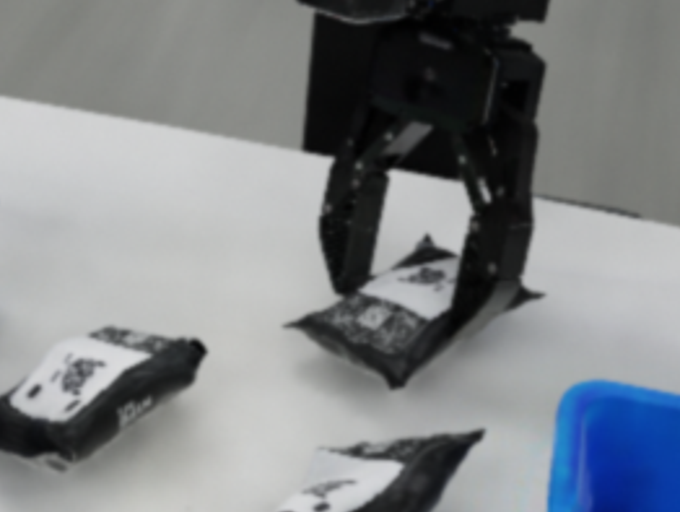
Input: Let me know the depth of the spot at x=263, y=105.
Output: The spot at x=263, y=105 sits about 259 centimetres away.
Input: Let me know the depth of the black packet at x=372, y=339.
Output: The black packet at x=372, y=339 sits about 93 centimetres away.
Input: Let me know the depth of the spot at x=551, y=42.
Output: The spot at x=551, y=42 sits about 282 centimetres away.
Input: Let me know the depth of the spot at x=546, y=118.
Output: The spot at x=546, y=118 sits about 264 centimetres away.
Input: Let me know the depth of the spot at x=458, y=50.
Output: The spot at x=458, y=50 sits about 91 centimetres away.
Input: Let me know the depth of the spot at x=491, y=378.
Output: The spot at x=491, y=378 sits about 97 centimetres away.
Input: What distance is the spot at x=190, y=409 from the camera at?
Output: Roughly 92 centimetres from the viewpoint.
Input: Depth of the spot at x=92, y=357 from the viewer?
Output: I'd say 88 centimetres.
